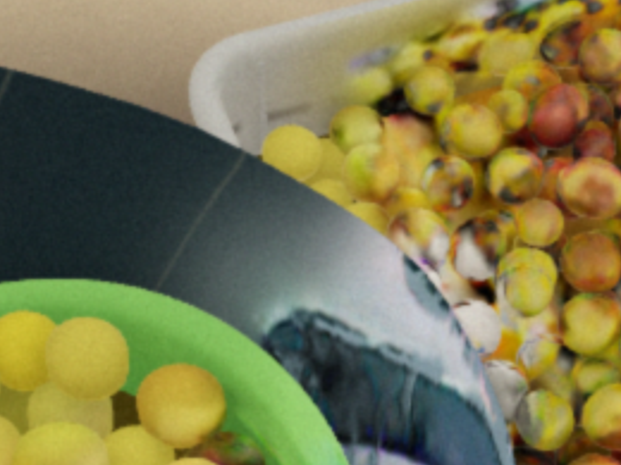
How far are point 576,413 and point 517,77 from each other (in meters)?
0.207

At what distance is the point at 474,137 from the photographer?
0.962m

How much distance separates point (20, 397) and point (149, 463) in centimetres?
6.6

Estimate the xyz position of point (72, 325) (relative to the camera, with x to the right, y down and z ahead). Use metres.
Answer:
(-0.085, 0.033, 0.627)

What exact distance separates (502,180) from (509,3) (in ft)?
0.343

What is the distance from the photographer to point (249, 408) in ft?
2.071

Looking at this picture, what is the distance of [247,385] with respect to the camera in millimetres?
620

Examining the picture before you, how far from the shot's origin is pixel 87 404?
0.639 m

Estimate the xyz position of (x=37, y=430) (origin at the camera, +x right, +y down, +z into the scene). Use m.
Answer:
(-0.097, 0.070, 0.616)

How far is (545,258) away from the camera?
2.979 feet

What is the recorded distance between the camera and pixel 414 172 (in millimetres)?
996

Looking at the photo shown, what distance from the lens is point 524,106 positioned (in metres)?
0.975

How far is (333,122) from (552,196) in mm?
130

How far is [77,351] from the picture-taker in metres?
0.621

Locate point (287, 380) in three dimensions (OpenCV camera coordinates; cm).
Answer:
(-0.8, 5.2, 61.5)

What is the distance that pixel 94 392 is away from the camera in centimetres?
62.8
